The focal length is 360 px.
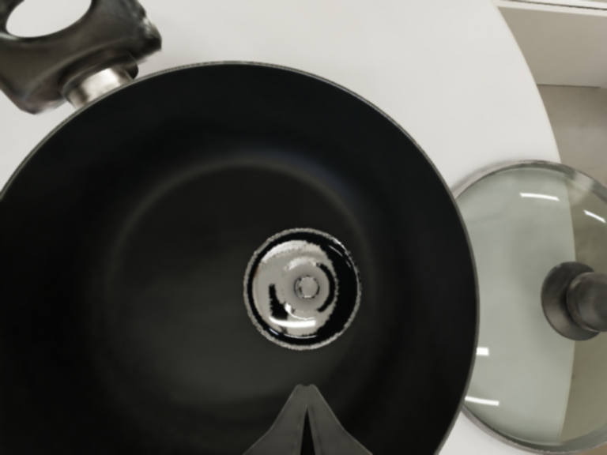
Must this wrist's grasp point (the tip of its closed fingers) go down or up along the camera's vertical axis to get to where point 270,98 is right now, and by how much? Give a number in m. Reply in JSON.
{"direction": "up", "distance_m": 0.132}

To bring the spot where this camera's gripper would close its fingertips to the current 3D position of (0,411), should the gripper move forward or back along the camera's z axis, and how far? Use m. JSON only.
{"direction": "forward", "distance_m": 0.046}

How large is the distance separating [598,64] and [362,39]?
1231 mm

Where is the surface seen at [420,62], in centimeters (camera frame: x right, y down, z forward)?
(10.9, -15.4, 33.5)

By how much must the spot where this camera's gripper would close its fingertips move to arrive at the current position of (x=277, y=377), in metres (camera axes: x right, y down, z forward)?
(-0.020, 0.059, 0.156)

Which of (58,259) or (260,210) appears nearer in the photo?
(58,259)

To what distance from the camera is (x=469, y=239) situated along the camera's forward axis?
19.7 cm

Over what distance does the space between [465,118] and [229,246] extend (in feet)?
0.799

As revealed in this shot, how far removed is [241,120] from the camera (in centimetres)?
25.4

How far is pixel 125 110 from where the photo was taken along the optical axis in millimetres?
194

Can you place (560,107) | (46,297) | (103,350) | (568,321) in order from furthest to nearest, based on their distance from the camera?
1. (560,107)
2. (568,321)
3. (103,350)
4. (46,297)

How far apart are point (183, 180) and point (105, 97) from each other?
10.5 centimetres

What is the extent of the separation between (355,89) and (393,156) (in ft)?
0.406

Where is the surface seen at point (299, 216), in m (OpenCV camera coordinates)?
(-0.003, -0.009, 0.290)

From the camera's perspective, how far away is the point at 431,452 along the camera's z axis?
7.04 inches

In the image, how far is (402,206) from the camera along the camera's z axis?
25.0 cm

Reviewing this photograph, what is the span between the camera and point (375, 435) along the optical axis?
0.222m

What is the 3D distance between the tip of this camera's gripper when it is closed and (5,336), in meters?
0.158

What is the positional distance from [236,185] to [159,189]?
0.058 meters

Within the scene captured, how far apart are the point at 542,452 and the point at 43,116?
466mm

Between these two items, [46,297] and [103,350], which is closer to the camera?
[46,297]

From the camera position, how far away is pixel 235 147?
0.918 ft

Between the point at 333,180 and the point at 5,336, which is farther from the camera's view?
the point at 333,180

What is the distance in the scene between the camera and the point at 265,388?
266mm

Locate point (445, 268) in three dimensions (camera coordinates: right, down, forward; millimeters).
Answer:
(87, 25, 221)

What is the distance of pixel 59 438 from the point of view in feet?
0.597

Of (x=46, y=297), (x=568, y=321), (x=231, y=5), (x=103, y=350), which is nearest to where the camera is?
(x=46, y=297)
